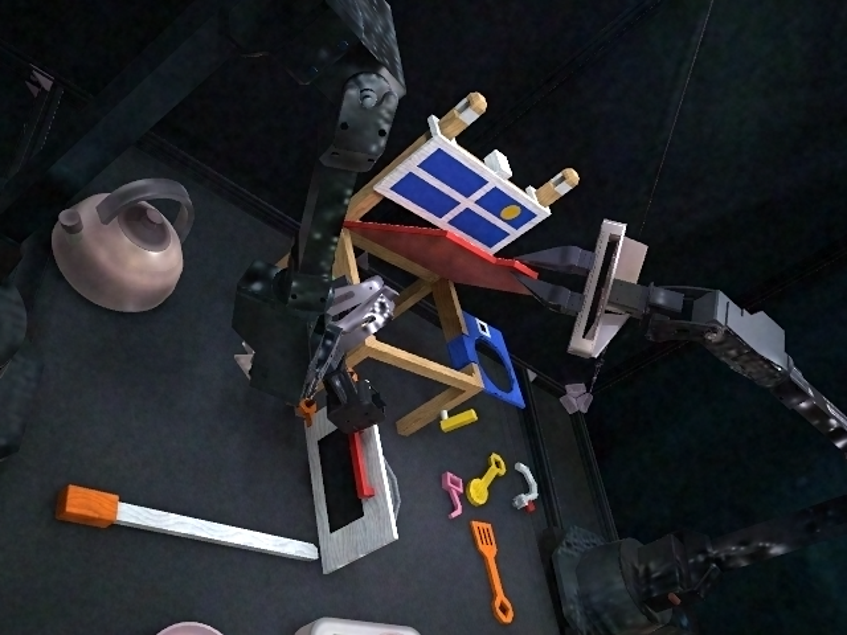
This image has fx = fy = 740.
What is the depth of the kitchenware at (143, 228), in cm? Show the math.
True size ~ 4.0 cm
Edges: (131, 241), (160, 213)
Size in the image = sqrt((160 - 131)**2 + (241 - 213)**2) = 40 px
Depth = focal length * true size / size in the image = 740 * 4.0 / 40 = 74.0 cm
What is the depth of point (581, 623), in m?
1.013
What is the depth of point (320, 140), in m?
0.420
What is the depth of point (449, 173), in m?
0.860
